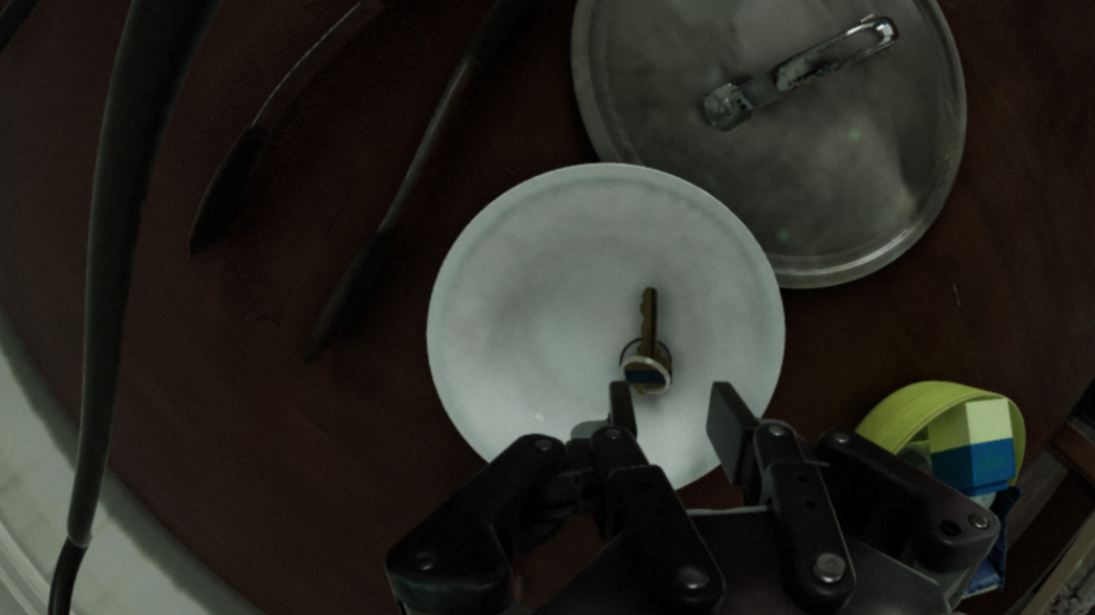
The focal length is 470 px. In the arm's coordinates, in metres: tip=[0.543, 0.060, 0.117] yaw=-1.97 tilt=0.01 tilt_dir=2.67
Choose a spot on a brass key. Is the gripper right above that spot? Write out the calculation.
Brass key: at (648, 355)
Where the gripper would land: (656, 368)
Offset right in the picture ≈ -0.003 m
Offset up in the picture ≈ 0.005 m
Picture right, in the arm's axes = (cos(yaw), sin(yaw)) = (cos(-1.97), sin(-1.97)) = (-0.389, -0.921)
Picture up, in the arm's axes = (-sin(yaw), cos(yaw)) = (0.921, -0.389)
Move = offset right * picture right + offset up * picture up = -0.003 * (-0.389, -0.921) + 0.005 * (0.921, -0.389) = (0.006, 0.001) m
Target = tip + move = (0.543, 0.060) + (0.006, 0.001) = (0.549, 0.061) m
Distance to move = sqrt(0.006^2 + 0.001^2) = 0.006 m
Lined up (within 0.02 m)? 0.006 < 0.02, so yes
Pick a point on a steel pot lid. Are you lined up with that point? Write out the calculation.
Steel pot lid: at (767, 105)
Where the gripper would land: (656, 368)
Offset right in the picture ≈ 0.040 m
Offset up in the picture ≈ 0.113 m
Picture right, in the arm's axes = (cos(yaw), sin(yaw)) = (cos(-1.97), sin(-1.97)) = (-0.389, -0.921)
Picture up, in the arm's axes = (-sin(yaw), cos(yaw)) = (0.921, -0.389)
Move = offset right * picture right + offset up * picture up = 0.040 * (-0.389, -0.921) + 0.113 * (0.921, -0.389) = (0.089, -0.081) m
Target = tip + move = (0.543, 0.060) + (0.089, -0.081) = (0.632, -0.021) m
Distance to move = sqrt(0.089^2 + (-0.081)^2) = 0.120 m
Lined up (within 0.02 m)? 0.120 >= 0.02, so no
